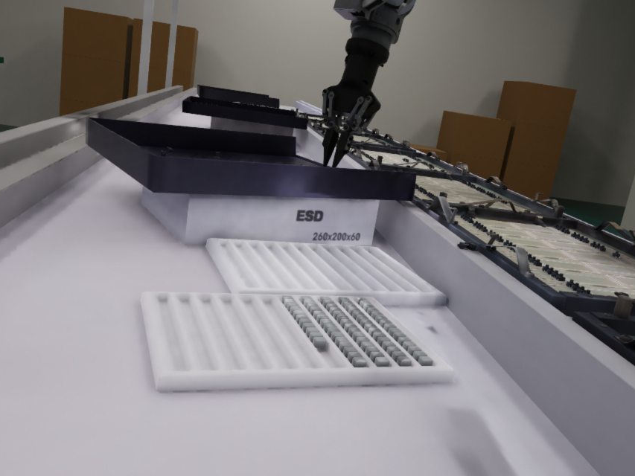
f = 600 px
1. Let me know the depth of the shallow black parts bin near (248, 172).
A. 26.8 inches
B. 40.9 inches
A.
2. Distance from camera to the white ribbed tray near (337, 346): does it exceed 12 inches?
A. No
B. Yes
B.
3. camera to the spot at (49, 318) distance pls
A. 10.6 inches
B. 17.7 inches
B.
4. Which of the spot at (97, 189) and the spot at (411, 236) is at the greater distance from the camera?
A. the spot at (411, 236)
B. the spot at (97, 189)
B.
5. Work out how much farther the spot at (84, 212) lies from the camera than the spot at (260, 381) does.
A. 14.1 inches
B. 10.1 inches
A.
